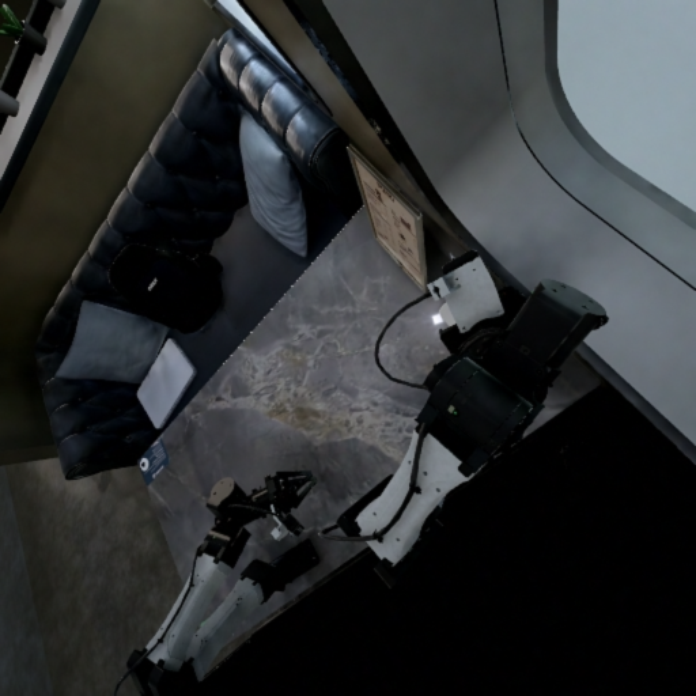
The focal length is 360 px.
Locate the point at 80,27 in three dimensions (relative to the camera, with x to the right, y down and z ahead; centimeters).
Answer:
(-76.7, -92.0, 103.9)

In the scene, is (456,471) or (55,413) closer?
(456,471)

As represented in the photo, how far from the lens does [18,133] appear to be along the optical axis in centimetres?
116.3

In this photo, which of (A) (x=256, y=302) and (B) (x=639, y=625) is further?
(A) (x=256, y=302)

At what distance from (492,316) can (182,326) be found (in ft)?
5.178

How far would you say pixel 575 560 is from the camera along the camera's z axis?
3.072ft

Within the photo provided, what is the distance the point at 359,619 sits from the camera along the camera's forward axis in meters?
1.212

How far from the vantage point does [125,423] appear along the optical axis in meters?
1.744

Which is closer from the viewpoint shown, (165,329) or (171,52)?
(171,52)

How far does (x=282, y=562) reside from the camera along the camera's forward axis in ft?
3.151

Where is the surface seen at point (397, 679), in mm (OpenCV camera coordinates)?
(156, 1037, 1134)

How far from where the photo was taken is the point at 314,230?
1.443m

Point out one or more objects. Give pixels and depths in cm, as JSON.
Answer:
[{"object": "black backpack", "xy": [161, 292], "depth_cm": 156.3}, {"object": "pale flat rectangle", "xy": [167, 381], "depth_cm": 177.8}, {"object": "blue card", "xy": [159, 451], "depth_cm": 133.1}, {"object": "grey cushion", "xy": [135, 340], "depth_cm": 172.1}, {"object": "menu stand", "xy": [390, 210], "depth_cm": 71.9}]

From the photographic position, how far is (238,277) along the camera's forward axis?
163.2cm

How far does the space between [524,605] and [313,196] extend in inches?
60.17

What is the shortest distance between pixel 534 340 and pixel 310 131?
3.152ft

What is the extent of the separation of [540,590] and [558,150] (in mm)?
1061

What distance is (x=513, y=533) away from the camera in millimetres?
1012
